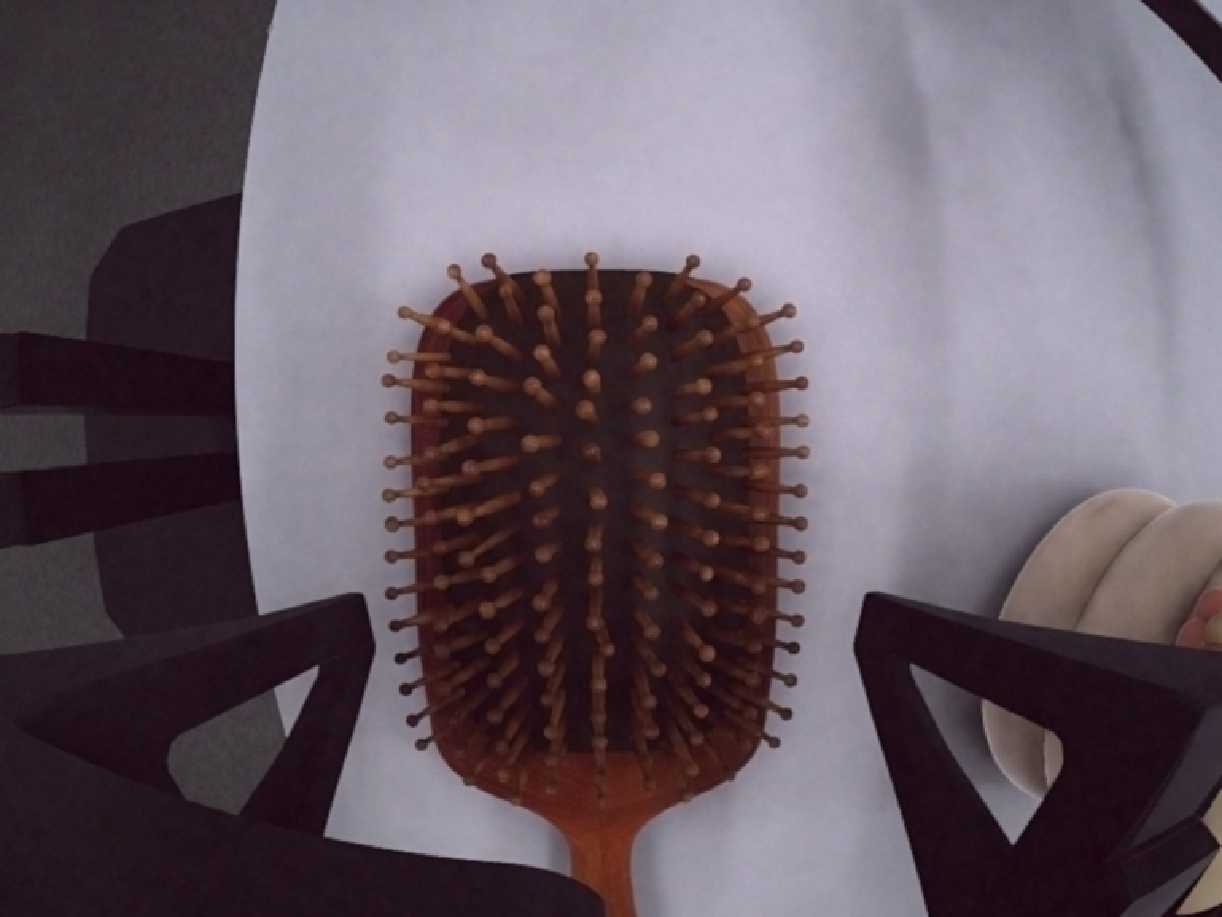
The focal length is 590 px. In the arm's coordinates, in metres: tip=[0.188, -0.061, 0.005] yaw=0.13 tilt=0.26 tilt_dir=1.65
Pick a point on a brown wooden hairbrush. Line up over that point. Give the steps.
Brown wooden hairbrush: pixel (643, 421)
Spot straight below the gripper: (614, 619)
Error right in the picture ≈ 0.005 m
Error up in the picture ≈ 0.040 m
Picture right, in the arm's axes = (cos(yaw), sin(yaw)) = (cos(0.13), sin(0.13)) = (0.992, 0.130)
Picture up, in the arm's axes = (-sin(yaw), cos(yaw)) = (-0.130, 0.992)
Move = error right × picture right + error up × picture up = 0.005 × (0.992, 0.130) + 0.040 × (-0.130, 0.992) = (0.000, 0.040) m
Goal = tip + move = (0.188, -0.061) + (0.000, 0.040) = (0.188, -0.021) m
Distance to move = √(0.000² + 0.040²) = 0.040 m
Lined up before moving (within 0.02 m)? 0.040 ≥ 0.02, so no
